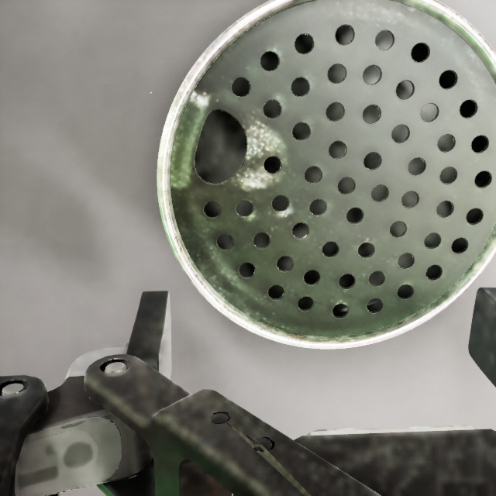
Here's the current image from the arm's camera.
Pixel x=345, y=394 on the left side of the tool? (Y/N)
N.
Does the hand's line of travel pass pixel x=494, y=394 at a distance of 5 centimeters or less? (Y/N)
N.
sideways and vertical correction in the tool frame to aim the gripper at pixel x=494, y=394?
Right: 7 centimeters, down: 5 centimeters.
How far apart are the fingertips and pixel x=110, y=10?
10 centimeters.
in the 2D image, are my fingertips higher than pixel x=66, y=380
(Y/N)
Y.
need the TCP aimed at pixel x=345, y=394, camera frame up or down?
Down.
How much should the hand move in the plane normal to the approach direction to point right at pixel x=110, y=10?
Left: 6 centimeters, up: 8 centimeters.
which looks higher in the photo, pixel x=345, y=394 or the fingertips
The fingertips.
